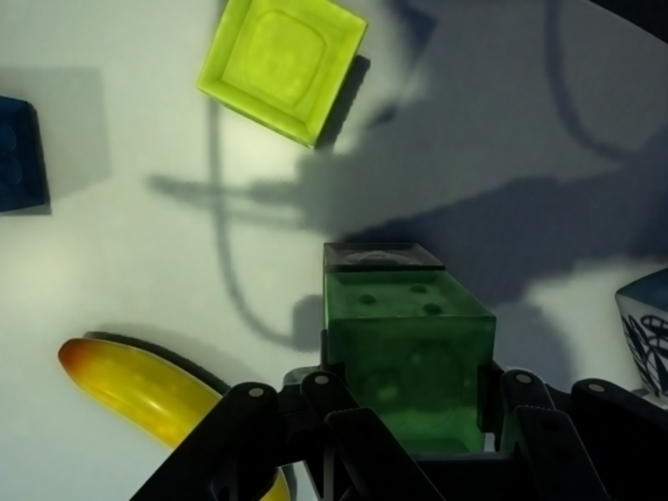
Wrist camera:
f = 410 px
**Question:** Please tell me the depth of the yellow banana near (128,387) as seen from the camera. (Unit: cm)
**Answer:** 21.4 centimetres

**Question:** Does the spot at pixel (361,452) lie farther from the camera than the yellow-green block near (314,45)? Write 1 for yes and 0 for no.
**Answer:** 0

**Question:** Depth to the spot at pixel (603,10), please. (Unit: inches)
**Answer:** 8.5 inches

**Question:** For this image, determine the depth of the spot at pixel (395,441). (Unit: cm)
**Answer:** 8.5 centimetres

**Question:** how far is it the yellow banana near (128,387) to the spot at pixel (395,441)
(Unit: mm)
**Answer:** 179 millimetres

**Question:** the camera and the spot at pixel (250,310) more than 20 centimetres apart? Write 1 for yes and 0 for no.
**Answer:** 1

